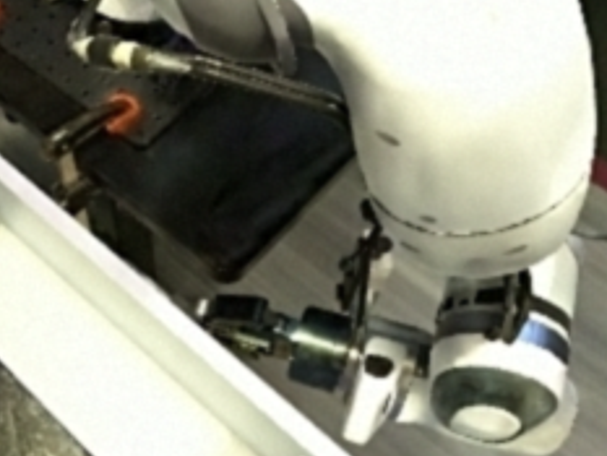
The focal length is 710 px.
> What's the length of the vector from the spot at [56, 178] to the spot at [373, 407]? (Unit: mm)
1171
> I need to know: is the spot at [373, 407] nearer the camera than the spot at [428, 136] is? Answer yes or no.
no
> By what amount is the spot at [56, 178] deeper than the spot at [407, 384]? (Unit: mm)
918
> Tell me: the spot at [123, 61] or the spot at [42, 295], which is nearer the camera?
spot at [123, 61]
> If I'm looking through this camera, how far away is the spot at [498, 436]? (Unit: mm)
597
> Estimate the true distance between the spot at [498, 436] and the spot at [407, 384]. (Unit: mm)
81
